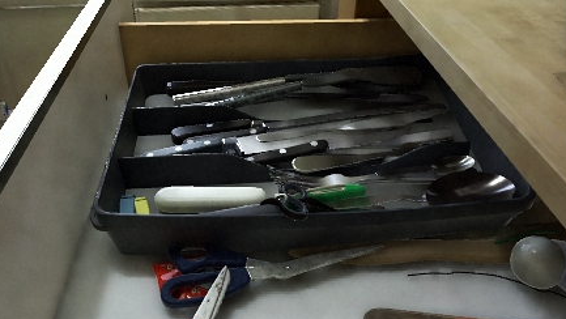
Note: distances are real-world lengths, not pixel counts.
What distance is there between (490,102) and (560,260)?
185mm

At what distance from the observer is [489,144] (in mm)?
580

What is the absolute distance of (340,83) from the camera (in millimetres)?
684

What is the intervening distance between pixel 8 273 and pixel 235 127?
0.33 m

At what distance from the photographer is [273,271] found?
439mm

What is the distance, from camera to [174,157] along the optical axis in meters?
0.52

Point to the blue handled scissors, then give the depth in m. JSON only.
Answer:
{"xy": [217, 256], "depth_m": 0.449}

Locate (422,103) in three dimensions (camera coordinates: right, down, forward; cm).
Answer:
(19.0, -7.7, 70.0)

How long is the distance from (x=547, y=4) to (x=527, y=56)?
0.447ft

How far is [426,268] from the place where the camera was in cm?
46.9

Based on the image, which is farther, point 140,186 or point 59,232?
point 140,186

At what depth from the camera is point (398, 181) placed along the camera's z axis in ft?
1.78

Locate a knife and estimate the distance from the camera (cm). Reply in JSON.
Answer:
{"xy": [279, 158], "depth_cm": 56.4}

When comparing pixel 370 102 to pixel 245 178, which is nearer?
pixel 245 178

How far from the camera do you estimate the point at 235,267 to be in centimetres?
44.6

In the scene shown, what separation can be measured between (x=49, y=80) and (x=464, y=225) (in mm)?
410

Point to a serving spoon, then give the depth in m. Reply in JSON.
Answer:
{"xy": [458, 187], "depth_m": 0.531}

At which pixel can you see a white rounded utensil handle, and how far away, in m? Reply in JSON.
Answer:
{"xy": [200, 200], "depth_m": 0.490}

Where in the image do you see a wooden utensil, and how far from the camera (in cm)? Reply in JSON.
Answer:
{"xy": [432, 251], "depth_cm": 46.8}

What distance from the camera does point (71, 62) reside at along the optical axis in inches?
18.66

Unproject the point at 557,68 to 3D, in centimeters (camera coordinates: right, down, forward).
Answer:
(19.1, -6.4, 36.3)

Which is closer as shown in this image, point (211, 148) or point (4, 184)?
point (4, 184)
